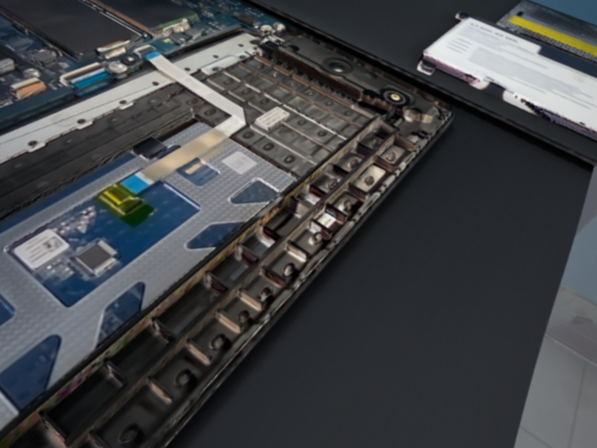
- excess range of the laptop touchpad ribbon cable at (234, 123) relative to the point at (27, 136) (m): 0.03
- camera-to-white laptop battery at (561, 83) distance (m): 0.27
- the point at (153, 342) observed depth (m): 0.11
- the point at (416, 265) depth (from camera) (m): 0.16
